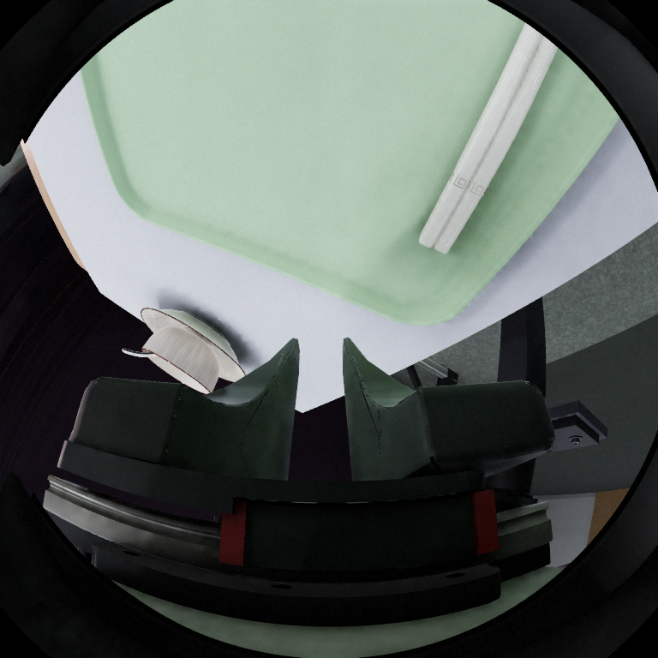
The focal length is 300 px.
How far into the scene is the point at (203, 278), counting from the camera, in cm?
26.7 centimeters
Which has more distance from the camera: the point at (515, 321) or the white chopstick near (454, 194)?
the point at (515, 321)
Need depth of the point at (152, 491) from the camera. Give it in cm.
2.7 centimeters
